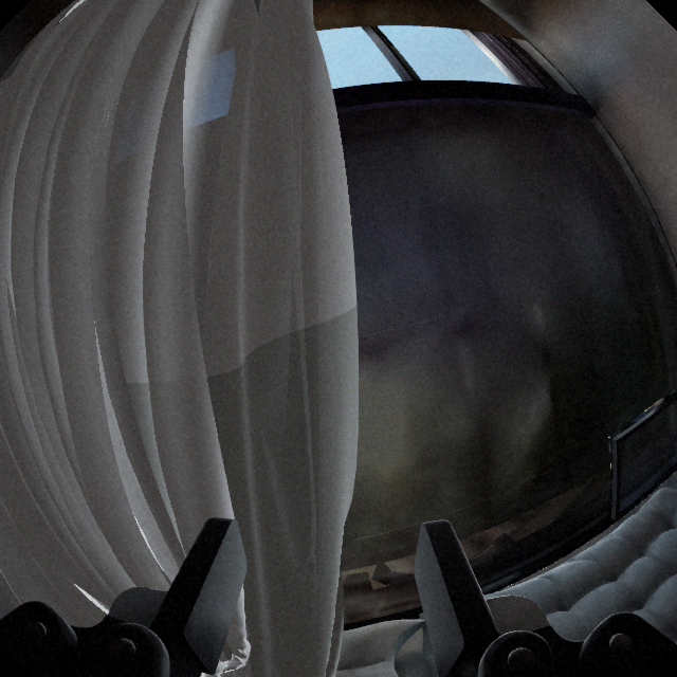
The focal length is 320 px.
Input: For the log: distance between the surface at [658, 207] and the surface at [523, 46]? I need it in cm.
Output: 61.0 cm
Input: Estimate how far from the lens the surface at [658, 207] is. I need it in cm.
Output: 38.9 cm
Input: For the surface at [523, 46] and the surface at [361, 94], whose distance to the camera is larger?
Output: The surface at [523, 46]
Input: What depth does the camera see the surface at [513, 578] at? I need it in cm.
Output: 32.8 cm
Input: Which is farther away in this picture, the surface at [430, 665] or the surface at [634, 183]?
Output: The surface at [634, 183]
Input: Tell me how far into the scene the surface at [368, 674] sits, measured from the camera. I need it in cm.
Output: 18.7 cm
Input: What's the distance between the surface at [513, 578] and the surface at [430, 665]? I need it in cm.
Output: 22.2 cm
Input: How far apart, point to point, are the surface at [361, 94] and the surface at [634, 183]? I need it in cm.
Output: 63.8 cm
